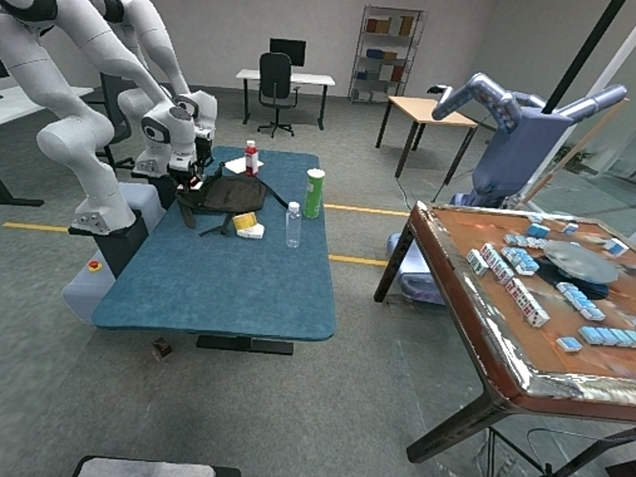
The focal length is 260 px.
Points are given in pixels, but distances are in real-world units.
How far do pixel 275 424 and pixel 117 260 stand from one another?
3.429 ft

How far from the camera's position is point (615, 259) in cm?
131.0

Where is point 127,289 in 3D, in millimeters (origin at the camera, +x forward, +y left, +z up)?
(761, 616, -163)

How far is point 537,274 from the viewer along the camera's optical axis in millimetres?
1140

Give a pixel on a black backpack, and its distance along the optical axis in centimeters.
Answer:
(228, 200), 117.5 centimeters

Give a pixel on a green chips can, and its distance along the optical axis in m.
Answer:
(315,185), 1.135 m

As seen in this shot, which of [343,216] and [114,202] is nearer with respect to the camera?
[114,202]

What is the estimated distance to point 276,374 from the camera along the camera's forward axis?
4.522 ft

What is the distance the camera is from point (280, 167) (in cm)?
162.8

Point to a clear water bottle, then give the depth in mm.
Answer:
(295,237), 1014 mm

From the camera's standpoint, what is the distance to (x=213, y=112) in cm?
113.7

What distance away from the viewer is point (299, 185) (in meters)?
1.476

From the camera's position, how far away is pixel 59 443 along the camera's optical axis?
3.154ft

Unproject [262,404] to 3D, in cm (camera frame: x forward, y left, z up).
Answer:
(124.7, 29.2, -83.9)

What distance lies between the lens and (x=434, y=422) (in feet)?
4.410

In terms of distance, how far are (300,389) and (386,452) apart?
470 mm

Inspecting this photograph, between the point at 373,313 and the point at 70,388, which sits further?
the point at 373,313

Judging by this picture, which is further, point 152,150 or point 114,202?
point 152,150

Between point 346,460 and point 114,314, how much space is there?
1145mm

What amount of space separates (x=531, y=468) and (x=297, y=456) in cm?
106.2
